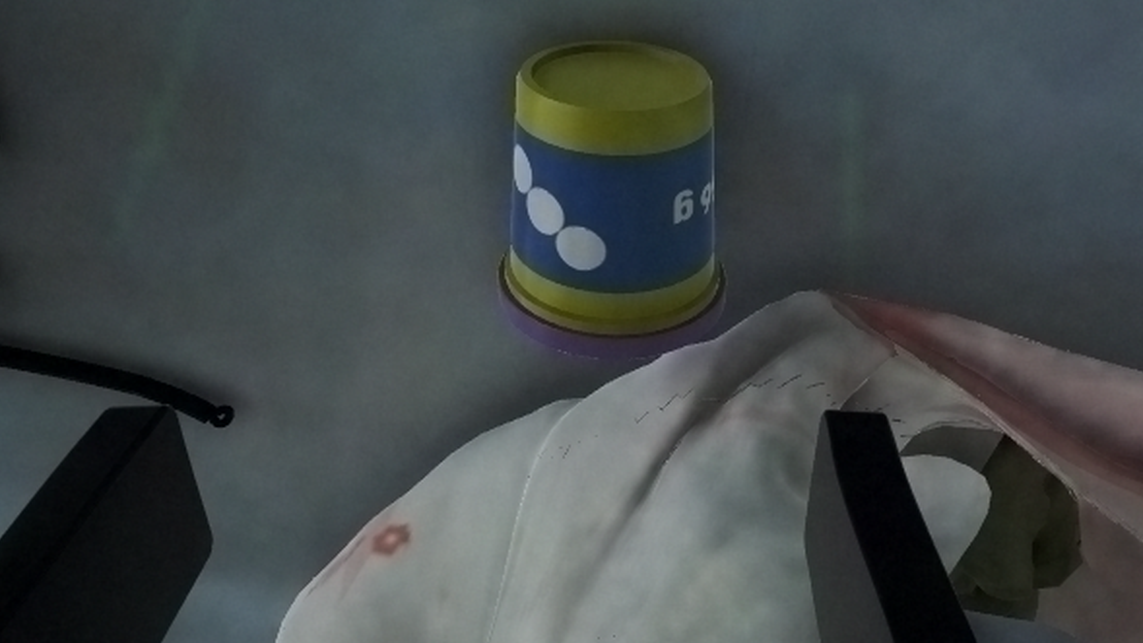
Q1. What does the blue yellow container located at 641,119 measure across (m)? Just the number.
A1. 0.040

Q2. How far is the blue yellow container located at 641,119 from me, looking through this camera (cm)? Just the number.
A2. 16.2

